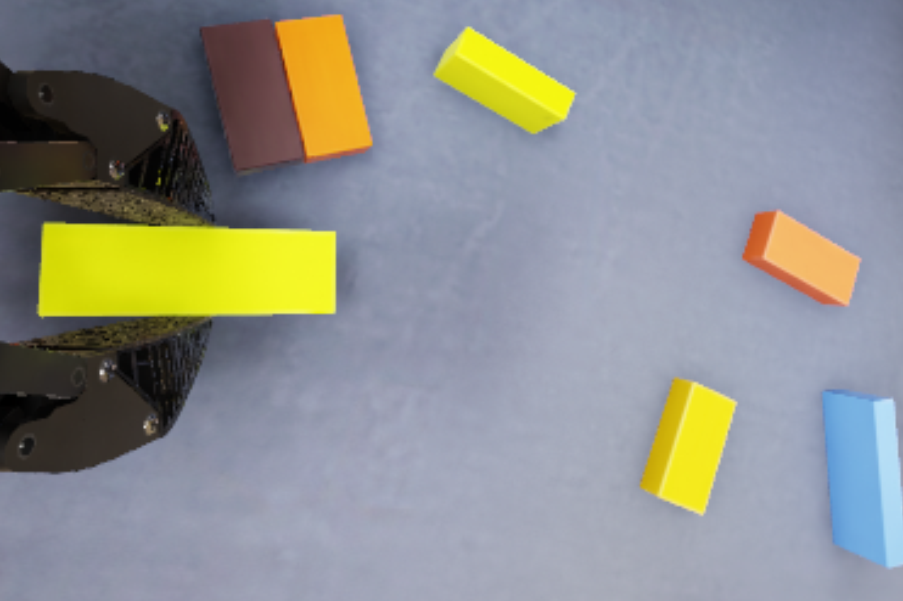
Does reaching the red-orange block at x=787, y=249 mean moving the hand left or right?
right
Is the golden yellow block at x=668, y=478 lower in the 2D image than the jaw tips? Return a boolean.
True
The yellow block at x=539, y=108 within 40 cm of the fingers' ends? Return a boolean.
True
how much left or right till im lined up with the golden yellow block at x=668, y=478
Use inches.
right: 7
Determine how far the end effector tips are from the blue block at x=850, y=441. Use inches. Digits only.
13
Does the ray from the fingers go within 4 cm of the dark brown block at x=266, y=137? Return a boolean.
False
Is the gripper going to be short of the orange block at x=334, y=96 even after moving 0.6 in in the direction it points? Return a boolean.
True
